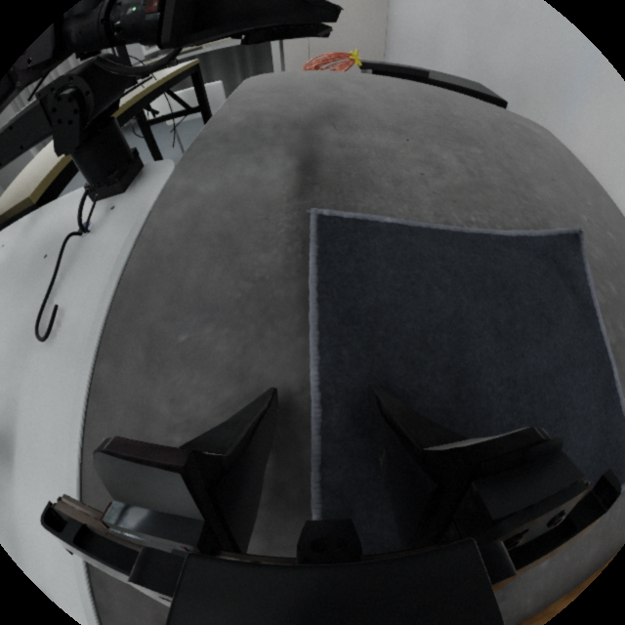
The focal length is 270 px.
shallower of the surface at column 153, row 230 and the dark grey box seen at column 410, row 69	the surface at column 153, row 230
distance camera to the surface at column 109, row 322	15.0 centimeters
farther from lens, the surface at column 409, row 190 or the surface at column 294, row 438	the surface at column 409, row 190
